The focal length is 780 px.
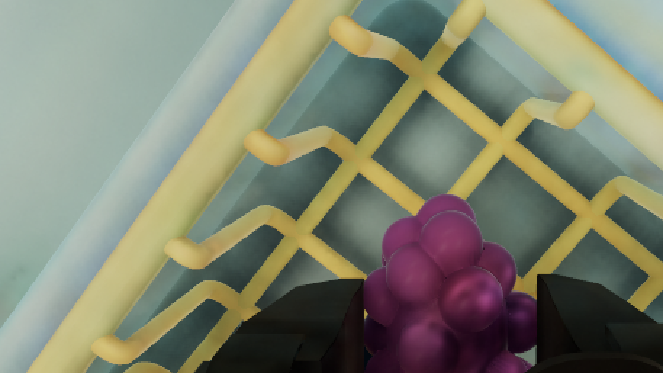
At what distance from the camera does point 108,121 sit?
0.213m

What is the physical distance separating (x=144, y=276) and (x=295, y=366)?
0.140ft

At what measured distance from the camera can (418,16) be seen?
0.628ft

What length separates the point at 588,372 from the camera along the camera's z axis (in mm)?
102

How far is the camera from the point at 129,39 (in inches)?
8.21

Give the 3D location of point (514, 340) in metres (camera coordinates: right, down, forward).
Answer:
(0.038, 0.032, 0.157)

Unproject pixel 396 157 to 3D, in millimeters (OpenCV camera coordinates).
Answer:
(17, -7, 198)

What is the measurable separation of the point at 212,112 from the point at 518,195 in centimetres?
8.5

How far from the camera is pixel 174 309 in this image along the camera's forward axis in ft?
0.580

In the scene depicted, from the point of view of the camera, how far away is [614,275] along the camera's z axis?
0.195 meters

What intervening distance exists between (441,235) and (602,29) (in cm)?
4.7

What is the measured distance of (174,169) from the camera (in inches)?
5.69

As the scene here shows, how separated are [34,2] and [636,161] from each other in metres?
0.151

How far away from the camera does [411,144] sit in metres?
0.197

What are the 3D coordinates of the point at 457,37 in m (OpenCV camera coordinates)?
(0.022, -0.026, 0.136)

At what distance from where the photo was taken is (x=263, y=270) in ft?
0.654

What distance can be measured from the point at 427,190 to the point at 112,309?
0.084m
